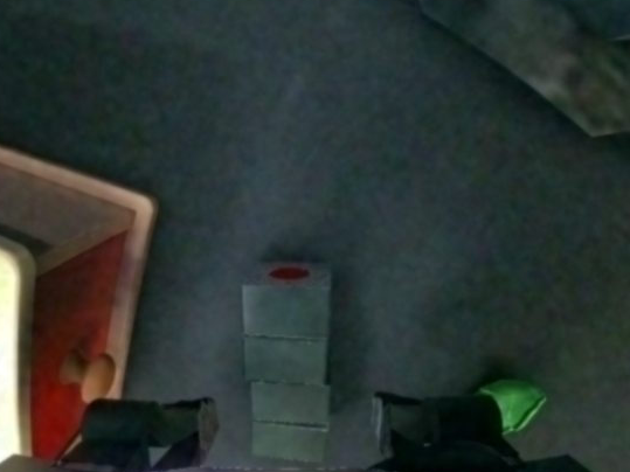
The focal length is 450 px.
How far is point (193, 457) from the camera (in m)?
0.155
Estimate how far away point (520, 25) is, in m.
0.138
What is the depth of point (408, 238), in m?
0.210
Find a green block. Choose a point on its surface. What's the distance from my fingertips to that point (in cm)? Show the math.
Where the fingertips would meet: pixel (295, 409), depth ~ 19.1 cm
Green block: pixel (310, 403), depth ~ 19.9 cm
Forward = object depth - fingertip depth = 19.9 - 19.1 = 0.8 cm
Right of the fingertips ~ 0.6 cm
Down from the fingertips ~ -0.1 cm
Distance = sqrt(forward**2 + right**2 + down**2) = sqrt(0.8**2 + 0.6**2 + (-0.1)**2) = 1.0 cm
